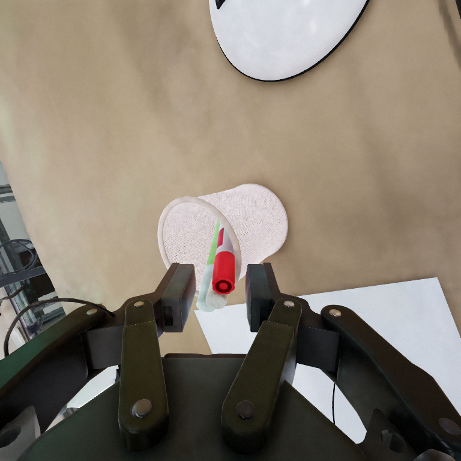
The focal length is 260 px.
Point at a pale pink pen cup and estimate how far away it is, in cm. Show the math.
Location: (268, 237)
Endpoints: (161, 255), (286, 216)
Size in the image = sqrt((286 - 161)^2 + (255 - 216)^2) = 131 px
Physical size: about 12.6 cm
Depth = focal length * physical size / size in the image = 260 * 12.6 / 131 = 25.0 cm
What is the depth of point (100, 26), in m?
0.338
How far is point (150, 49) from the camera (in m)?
0.301
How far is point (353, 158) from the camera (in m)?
0.214
